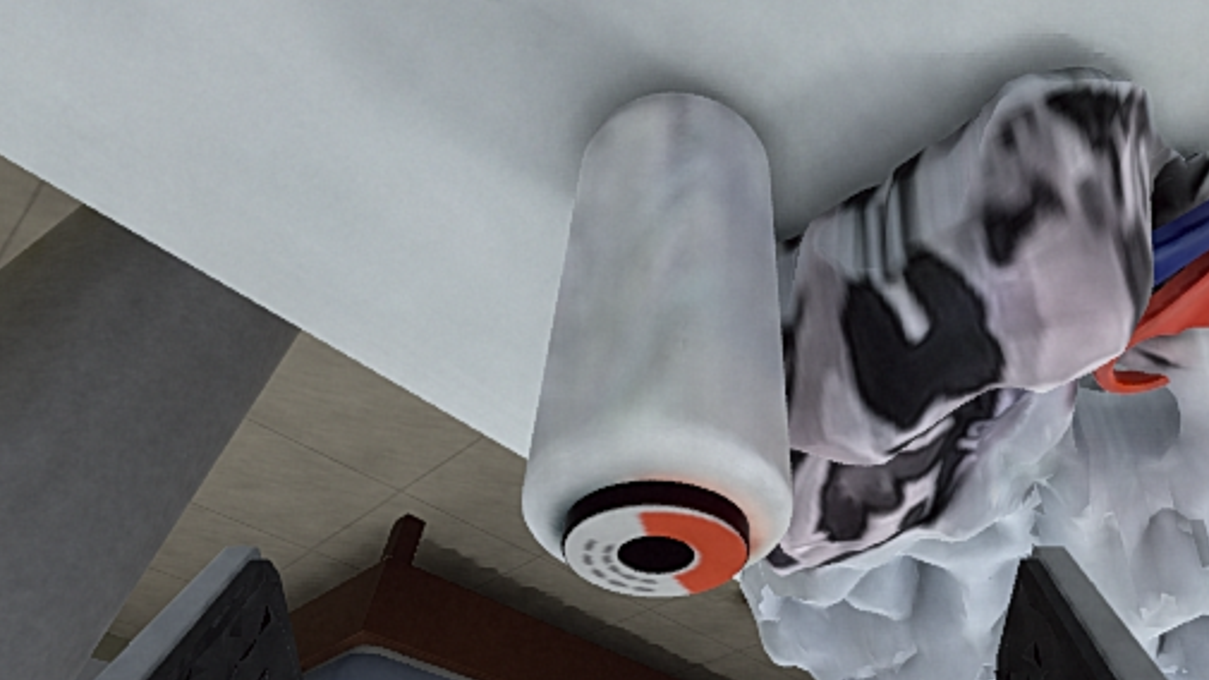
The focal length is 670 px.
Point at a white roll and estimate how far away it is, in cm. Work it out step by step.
Pixel: (657, 209)
Edges: (548, 344), (782, 344)
Size in pixels = 782 - 548 = 234 px
Physical size ~ 4.2 cm
Distance from the camera = focal length * physical size / size in pixels = 670 * 4.2 / 234 = 12.0 cm
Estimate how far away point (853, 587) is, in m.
0.237
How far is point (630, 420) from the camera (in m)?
0.094
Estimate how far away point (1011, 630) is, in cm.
8.6
